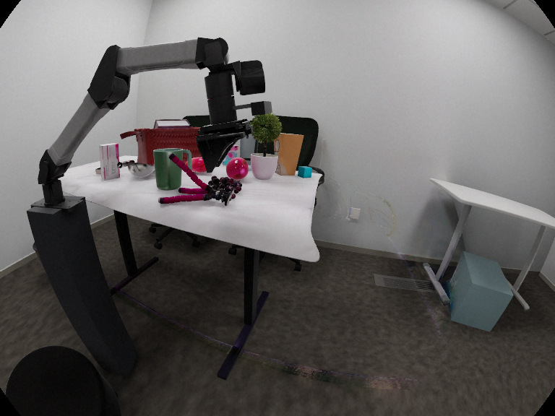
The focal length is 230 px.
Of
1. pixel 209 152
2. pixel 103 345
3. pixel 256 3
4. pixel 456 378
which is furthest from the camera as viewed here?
pixel 256 3

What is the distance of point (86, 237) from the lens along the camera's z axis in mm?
498

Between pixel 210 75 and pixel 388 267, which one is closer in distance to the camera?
pixel 210 75

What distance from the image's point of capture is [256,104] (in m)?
0.384

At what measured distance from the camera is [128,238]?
3.738 ft

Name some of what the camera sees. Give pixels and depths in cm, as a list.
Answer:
- pink round fruit (238, 167): 71.3 cm
- green potted plant (264, 128): 72.9 cm
- flexible tripod (212, 193): 51.2 cm

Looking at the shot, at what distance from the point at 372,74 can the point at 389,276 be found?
1484mm

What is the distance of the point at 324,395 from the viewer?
2.188ft

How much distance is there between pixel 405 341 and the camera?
0.909 metres

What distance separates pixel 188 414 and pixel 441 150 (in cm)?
212.6

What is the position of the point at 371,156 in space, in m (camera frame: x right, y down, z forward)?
(0.694, -0.380, 1.549)

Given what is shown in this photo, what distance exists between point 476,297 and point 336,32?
2.019 meters

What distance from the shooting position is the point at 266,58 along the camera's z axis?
1512 mm

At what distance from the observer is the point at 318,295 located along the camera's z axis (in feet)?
4.206

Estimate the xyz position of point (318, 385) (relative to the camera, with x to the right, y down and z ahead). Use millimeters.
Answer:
(165, 716, 715)

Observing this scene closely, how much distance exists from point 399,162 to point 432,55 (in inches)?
36.12

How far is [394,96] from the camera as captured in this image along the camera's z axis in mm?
1363

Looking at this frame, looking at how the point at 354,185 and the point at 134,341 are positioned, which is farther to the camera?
the point at 354,185
